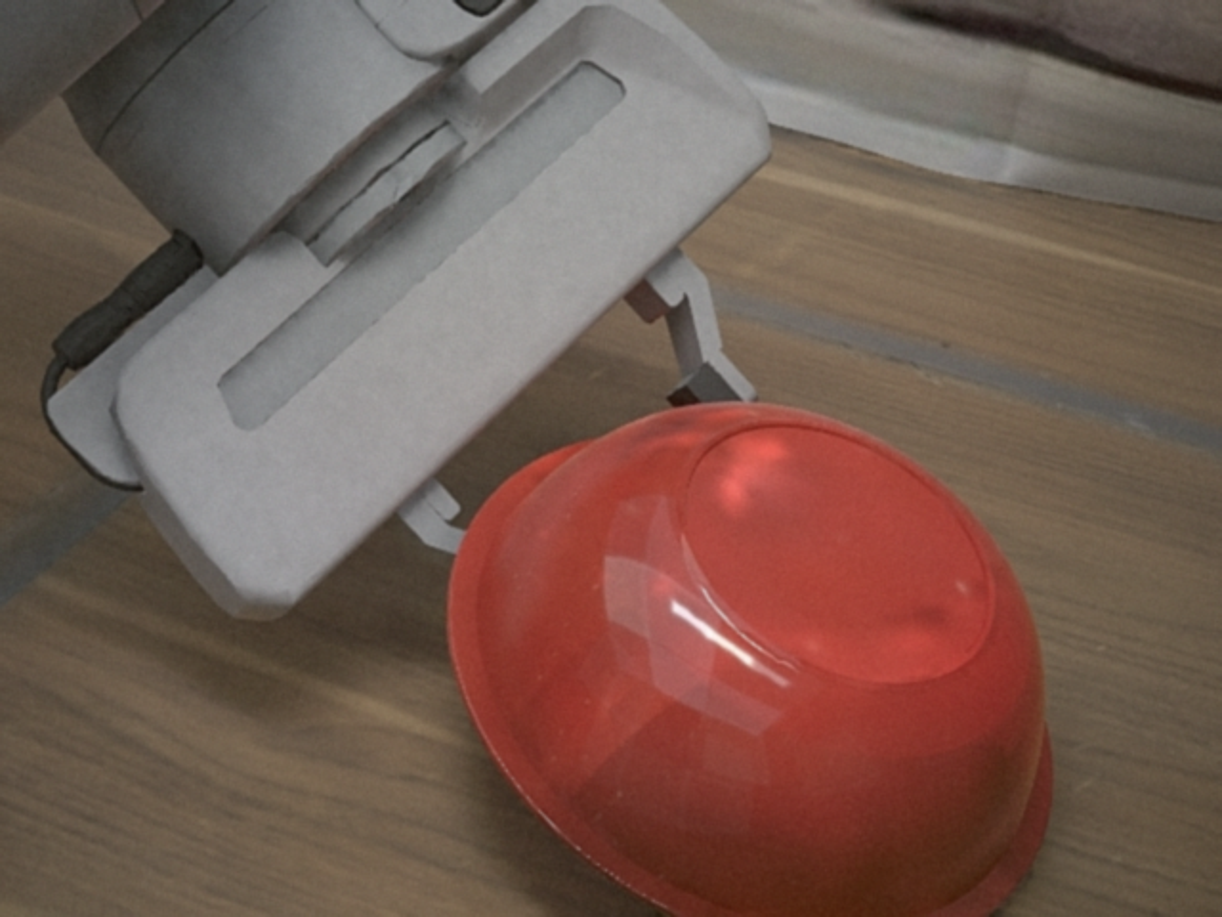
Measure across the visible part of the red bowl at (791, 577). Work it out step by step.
Real size ≈ 14.5 cm
Edge pixels: (450, 659), (1042, 659)
Size in pixels = 1042 - 450 = 592 px
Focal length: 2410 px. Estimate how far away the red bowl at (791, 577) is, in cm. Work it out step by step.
Distance = focal length · real size / size in pixels = 2410 · 14.5 / 592 = 59.0 cm
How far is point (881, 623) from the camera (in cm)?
57.3
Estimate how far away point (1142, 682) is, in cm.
67.5
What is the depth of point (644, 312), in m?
0.672
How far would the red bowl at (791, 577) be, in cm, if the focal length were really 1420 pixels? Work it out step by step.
Distance = focal length · real size / size in pixels = 1420 · 14.5 / 592 = 34.8 cm
